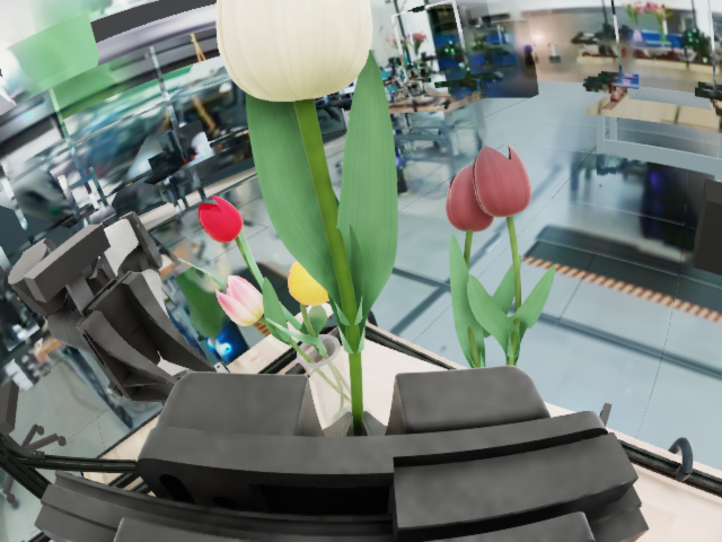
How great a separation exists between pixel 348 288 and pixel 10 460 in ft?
2.257

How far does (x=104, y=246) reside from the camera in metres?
0.295

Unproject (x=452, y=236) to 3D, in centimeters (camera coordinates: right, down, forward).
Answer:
(6.1, -2.3, 23.8)

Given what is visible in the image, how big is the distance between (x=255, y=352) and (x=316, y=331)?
0.588m

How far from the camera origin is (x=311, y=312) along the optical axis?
28.8 centimetres

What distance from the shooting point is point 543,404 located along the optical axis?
43 millimetres

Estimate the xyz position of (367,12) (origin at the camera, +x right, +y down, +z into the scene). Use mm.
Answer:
(1, -53, 63)

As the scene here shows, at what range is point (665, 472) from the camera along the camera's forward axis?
0.356 metres

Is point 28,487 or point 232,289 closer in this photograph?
point 232,289

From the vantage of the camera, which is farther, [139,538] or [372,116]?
[372,116]

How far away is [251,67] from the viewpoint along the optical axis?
0.061 m

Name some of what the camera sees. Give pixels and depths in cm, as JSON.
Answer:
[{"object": "pink tulip flower", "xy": [246, 304], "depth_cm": 30.6}, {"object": "orange yellow tulip flower", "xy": [298, 282], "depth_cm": 22.4}, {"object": "dark red tulip flower", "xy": [510, 174], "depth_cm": 19.9}]

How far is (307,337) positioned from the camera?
1.037 feet

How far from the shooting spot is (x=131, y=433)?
2.237 feet

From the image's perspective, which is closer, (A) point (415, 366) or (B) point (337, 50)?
(B) point (337, 50)

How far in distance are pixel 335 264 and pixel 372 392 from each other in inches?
16.33

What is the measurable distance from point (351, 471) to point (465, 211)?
219 mm

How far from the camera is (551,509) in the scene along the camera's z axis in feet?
0.099
